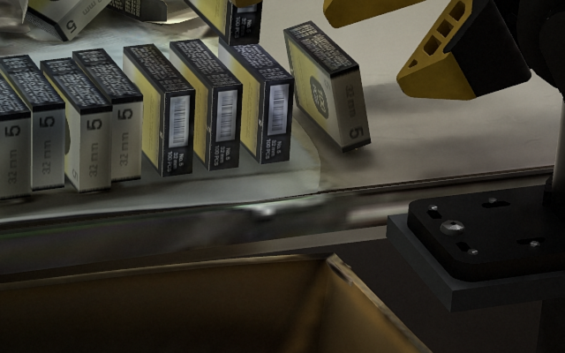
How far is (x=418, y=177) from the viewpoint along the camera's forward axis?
3.707ft

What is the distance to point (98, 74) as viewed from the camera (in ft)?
3.62

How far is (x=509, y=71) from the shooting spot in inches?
44.07

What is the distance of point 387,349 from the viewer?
3.433 ft

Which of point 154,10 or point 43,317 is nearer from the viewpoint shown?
point 43,317

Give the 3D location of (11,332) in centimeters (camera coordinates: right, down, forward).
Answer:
(-13.8, 7.9, 105.5)

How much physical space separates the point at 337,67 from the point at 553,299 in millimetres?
174

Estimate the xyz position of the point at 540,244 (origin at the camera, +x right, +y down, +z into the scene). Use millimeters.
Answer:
(125, 33, 1010)

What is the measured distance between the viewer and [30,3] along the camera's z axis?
1.28 m

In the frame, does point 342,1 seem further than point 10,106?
Yes

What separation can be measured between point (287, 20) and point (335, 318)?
28.5 centimetres

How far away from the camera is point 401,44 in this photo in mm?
1301

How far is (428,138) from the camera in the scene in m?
1.18

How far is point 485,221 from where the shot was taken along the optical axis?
1.03 m

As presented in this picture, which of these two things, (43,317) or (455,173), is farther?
(455,173)

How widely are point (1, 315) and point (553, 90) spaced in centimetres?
38.5

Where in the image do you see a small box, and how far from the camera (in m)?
(339, 92), 1.130 m
